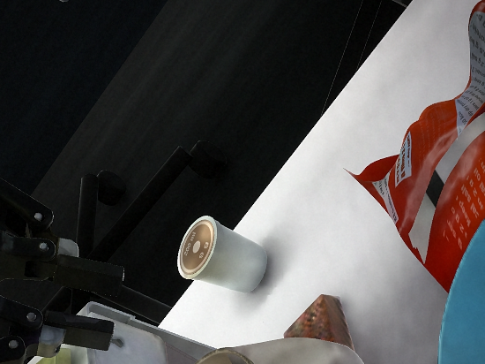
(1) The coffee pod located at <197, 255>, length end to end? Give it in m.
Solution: 0.058 meters
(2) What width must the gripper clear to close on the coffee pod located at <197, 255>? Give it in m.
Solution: 0.037 meters
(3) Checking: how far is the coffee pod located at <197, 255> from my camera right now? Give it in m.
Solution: 1.052 meters
